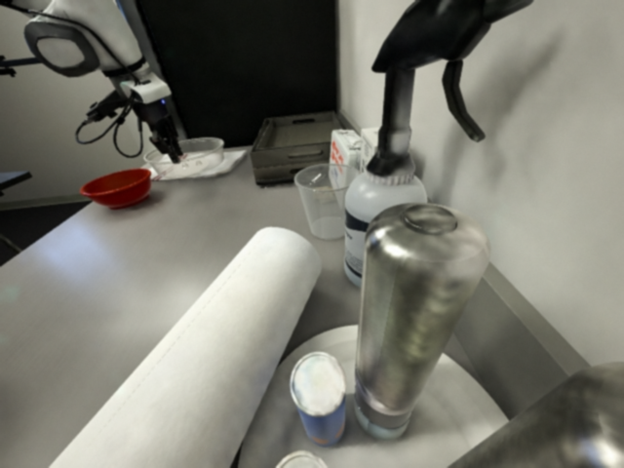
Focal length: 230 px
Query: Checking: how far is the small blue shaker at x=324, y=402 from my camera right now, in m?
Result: 0.158 meters.
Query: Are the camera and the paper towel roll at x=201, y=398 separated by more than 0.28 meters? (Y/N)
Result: N.
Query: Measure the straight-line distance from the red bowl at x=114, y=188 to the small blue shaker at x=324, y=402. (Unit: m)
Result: 0.817 meters.
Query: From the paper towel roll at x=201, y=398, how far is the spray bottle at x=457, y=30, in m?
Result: 0.309 meters.
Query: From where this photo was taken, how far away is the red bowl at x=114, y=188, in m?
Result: 0.678 meters.
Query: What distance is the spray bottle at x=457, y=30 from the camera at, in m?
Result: 0.161 meters.
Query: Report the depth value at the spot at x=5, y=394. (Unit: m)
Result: 0.268 meters.
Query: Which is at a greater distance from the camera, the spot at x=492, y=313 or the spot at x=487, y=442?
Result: The spot at x=492, y=313.
